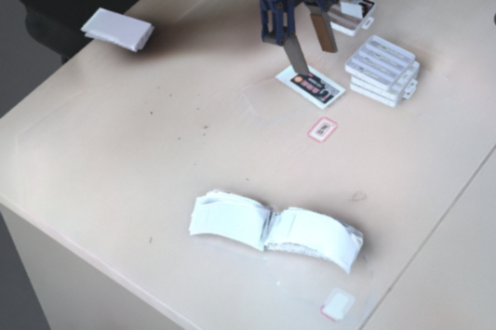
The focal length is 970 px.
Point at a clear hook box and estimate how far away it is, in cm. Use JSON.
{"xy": [391, 62], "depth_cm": 121.7}
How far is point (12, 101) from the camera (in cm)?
219.9
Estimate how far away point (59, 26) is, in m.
1.942
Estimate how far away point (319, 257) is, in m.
1.073
